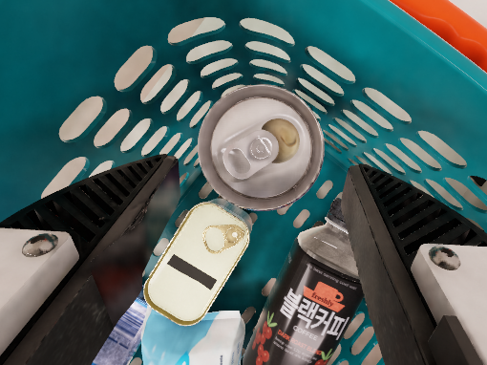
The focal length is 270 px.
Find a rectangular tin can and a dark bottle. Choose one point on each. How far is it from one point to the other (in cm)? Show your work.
Rectangular tin can: at (168, 283), depth: about 22.2 cm
Dark bottle: at (280, 352), depth: about 20.6 cm
Gap in the image plane: about 10.3 cm
Depth gap = 22.2 - 20.6 = 1.6 cm
Distance = sqrt(gap in the image plane^2 + depth gap^2) = sqrt(10.3^2 + 1.6^2) = 10.4 cm
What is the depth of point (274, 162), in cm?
11.9
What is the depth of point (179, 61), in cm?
13.9
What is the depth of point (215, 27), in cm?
27.2
